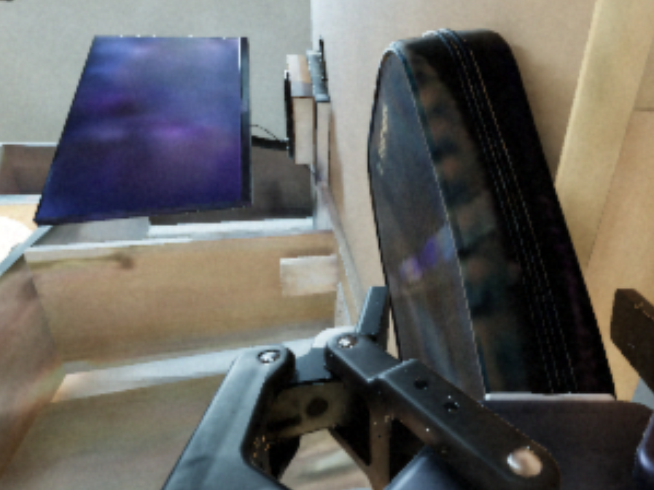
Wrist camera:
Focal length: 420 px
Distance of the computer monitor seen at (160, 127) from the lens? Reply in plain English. In this image, the depth of the computer monitor seen at (160, 127) is roughly 945 millimeters.
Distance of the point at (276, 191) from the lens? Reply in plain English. In this image, the depth of the point at (276, 191) is roughly 1396 millimeters.
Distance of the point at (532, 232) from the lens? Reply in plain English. In this image, the depth of the point at (532, 232) is roughly 136 millimeters.
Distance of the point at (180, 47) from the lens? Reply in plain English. In this image, the depth of the point at (180, 47) is roughly 1100 millimeters.
